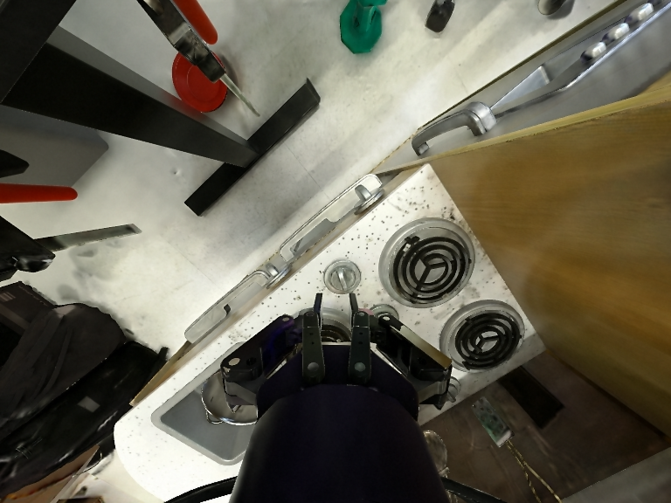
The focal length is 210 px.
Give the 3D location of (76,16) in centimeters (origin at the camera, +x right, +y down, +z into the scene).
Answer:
(-77.9, -70.8, 62.6)

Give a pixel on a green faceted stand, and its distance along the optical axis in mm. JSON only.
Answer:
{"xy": [364, 27], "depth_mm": 628}

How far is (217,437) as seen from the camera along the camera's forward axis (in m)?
0.408

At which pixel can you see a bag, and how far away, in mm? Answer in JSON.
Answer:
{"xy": [95, 338], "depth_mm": 801}

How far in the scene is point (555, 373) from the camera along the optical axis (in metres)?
0.328

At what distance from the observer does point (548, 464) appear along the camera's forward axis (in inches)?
10.62

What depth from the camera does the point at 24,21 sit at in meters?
0.105

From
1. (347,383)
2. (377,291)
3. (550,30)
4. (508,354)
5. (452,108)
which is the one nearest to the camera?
(347,383)

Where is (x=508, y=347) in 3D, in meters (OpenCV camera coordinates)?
(0.272, 0.151, 0.329)

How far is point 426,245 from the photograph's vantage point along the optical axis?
0.931 feet

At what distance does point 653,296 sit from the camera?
0.440 ft

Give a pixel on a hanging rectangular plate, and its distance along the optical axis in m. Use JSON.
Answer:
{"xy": [499, 441], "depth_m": 0.274}

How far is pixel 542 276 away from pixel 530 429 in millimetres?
252

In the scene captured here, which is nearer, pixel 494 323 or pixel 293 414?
pixel 293 414

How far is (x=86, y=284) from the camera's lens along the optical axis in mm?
871

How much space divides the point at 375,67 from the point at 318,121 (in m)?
0.253

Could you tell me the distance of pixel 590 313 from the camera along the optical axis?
199 millimetres

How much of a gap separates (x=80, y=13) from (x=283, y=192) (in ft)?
2.515

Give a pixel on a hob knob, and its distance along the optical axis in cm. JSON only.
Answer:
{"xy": [339, 279], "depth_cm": 27.6}

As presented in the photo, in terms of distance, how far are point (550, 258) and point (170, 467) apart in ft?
2.249

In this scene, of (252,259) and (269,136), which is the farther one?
(252,259)
